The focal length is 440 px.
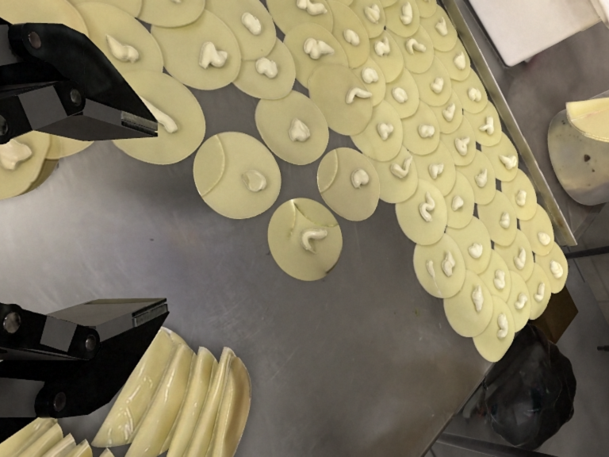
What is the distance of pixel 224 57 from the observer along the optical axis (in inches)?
17.91

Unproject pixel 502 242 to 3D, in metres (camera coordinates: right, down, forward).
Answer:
(0.290, 0.020, 0.624)

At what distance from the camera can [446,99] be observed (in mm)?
626

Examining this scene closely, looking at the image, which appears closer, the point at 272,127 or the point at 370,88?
the point at 272,127

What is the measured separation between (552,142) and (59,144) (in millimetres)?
718

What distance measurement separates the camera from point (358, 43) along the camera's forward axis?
21.87 inches

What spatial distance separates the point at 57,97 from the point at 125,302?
0.071 metres

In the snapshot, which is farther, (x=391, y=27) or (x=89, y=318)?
(x=391, y=27)

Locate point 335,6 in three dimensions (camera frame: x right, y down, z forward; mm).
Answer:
(40, -278, 554)

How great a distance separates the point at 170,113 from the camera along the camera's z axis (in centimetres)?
42.1

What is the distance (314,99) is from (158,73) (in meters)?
0.169

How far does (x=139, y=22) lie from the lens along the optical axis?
42.4 centimetres

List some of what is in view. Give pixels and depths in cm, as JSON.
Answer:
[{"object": "dumpling", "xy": [206, 428], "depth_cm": 35.8}]

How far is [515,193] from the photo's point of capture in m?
0.666

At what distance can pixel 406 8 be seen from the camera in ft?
2.021

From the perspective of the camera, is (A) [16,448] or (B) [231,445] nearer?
(A) [16,448]

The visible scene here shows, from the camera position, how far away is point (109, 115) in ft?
0.439
